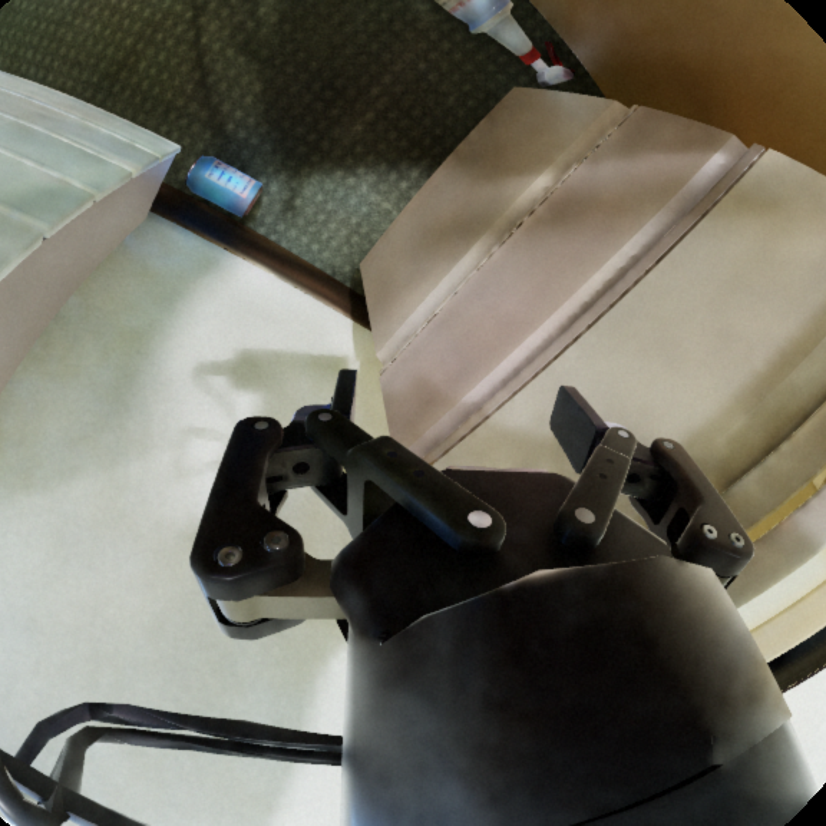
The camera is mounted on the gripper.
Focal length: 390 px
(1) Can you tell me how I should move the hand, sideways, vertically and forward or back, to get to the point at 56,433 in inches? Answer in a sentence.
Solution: The three-part move needed to put the fingertips on the point at 56,433 is 11.2 inches left, 1.9 inches down and 1.0 inches forward.
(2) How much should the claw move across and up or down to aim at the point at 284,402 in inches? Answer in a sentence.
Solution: Aligning the claw with the point at 284,402 in the tool frame takes 5.9 inches left and 5.0 inches down.
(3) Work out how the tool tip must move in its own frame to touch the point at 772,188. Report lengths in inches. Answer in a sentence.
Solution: My fingers reach the point at 772,188 once I move 7.7 inches right, 5.0 inches up and 0.6 inches forward.
